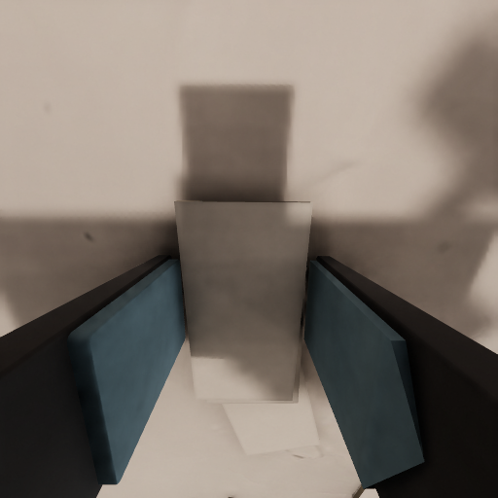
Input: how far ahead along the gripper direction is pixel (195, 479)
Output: 2.0 centimeters along the approach axis.
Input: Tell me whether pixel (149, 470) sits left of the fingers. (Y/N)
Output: Y.
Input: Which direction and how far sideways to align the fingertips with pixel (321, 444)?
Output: Probably 3.7 centimeters to the right.
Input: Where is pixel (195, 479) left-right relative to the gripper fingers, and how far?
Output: About 2.7 centimeters to the left.
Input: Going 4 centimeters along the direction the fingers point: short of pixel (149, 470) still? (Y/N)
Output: N.
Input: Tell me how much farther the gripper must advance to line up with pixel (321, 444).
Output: I'd say 1.5 centimeters.
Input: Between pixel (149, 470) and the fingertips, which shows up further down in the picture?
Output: Pixel (149, 470) is further down in the picture.
